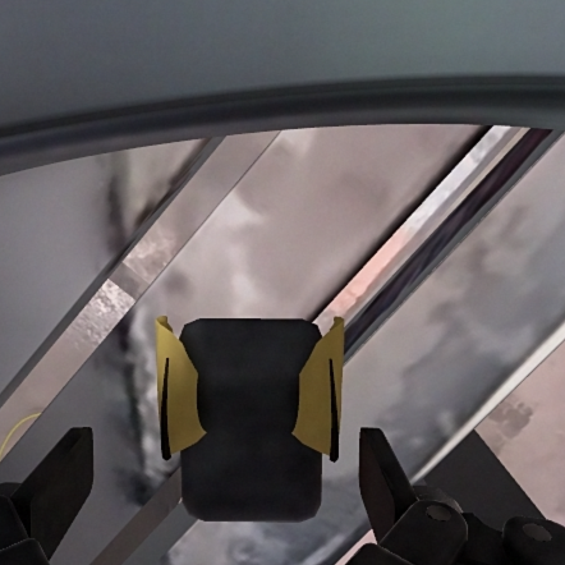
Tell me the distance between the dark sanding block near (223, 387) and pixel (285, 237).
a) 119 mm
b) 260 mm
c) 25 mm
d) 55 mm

d

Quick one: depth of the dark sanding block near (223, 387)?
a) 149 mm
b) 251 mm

a

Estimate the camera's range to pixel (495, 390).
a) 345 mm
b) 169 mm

b

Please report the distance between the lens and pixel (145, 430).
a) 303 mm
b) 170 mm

b

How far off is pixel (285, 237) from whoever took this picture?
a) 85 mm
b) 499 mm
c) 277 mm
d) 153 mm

d

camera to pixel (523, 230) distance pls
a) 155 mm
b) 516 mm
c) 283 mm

a

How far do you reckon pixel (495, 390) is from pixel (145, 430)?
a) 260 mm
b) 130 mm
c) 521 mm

b

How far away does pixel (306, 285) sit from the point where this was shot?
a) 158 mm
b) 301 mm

a

